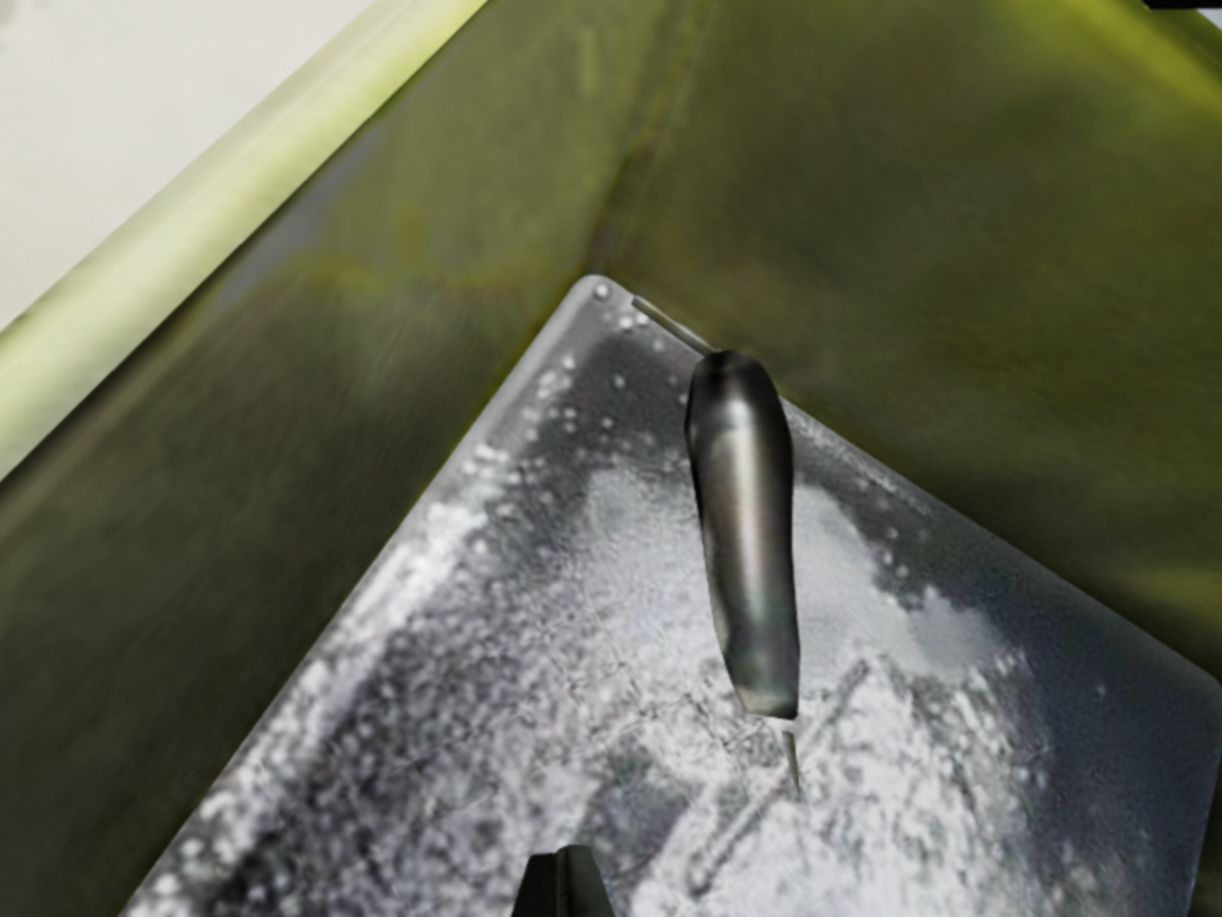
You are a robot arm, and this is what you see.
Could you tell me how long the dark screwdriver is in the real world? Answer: Roughly 13.1 cm.
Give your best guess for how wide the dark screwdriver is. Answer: Around 3.2 cm across.
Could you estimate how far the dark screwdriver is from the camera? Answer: It's roughly 22.2 cm from the lens.
